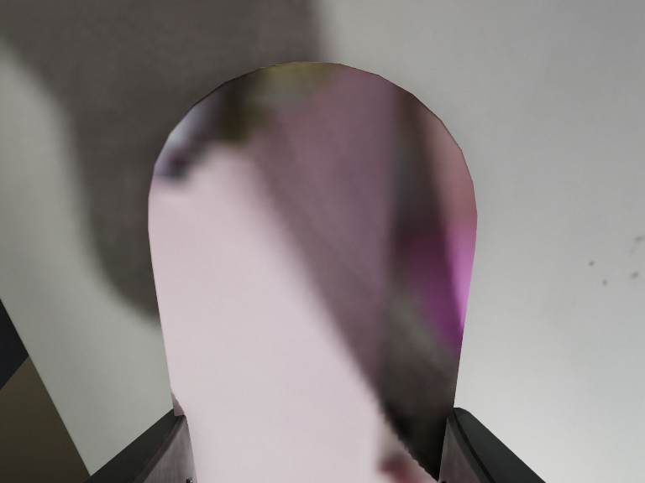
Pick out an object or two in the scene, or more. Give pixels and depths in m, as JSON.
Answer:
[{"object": "pink oval slab", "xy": [324, 302], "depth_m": 0.080}]

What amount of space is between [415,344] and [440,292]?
0.010m

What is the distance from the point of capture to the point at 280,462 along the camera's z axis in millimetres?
94

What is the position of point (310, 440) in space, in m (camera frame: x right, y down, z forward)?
(-0.002, 0.035, 0.092)

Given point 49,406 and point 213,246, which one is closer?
point 213,246

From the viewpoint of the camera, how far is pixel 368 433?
9.1 centimetres

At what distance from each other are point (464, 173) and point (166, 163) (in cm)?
4.1

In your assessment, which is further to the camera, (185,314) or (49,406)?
(49,406)

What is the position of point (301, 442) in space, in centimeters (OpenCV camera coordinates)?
(-0.4, 3.6, 9.2)

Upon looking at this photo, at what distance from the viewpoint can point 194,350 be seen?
0.084 meters

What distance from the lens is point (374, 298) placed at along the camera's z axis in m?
0.080

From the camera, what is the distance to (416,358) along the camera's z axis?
0.084m

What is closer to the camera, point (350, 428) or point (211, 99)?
point (211, 99)

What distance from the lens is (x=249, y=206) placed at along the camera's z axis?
74 millimetres

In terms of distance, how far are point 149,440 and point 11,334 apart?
7.37 inches

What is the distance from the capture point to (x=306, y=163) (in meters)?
0.071

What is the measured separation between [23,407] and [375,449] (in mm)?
1300

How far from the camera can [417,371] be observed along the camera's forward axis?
86 mm
